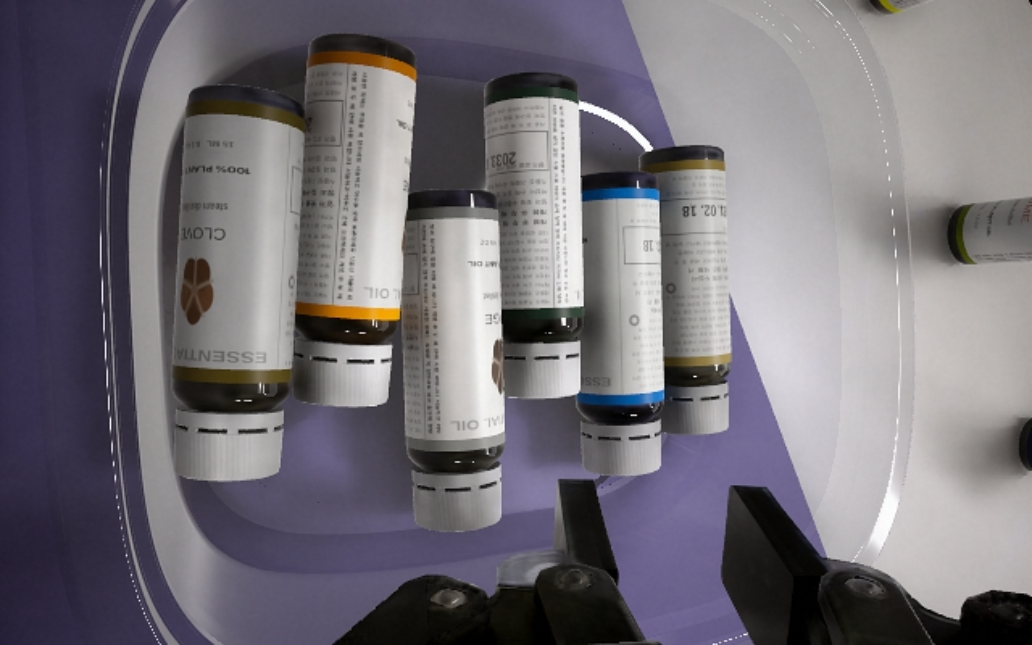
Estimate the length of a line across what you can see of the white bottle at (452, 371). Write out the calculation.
Physical span ≈ 6.4 cm
Endpoints: (447, 188), (456, 472)
Apparent span = √((456 − 447)² + (472 − 188)²) = 284 px
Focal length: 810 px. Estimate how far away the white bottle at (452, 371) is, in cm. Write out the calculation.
Distance = focal length × physical span / apparent span = 810 × 6.4 / 284 = 18.3 cm
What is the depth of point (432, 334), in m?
0.182
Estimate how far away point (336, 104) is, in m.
0.167
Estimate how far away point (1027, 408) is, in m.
0.342
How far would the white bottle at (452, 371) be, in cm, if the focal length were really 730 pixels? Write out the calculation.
Distance = focal length × physical span / apparent span = 730 × 6.4 / 284 = 16.5 cm
